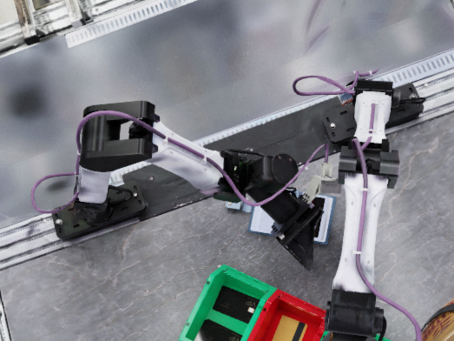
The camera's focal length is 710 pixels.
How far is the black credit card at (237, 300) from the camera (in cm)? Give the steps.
True span ≈ 5.5 cm
Endpoints: (230, 317), (241, 292)
Span in pixels = √((241 − 230)² + (317 − 292)²) = 27 px
Distance = focal length × true span / span in pixels = 710 × 5.5 / 27 = 144.6 cm
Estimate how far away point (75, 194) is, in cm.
133.0
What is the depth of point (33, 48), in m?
1.658
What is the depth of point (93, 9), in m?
1.664
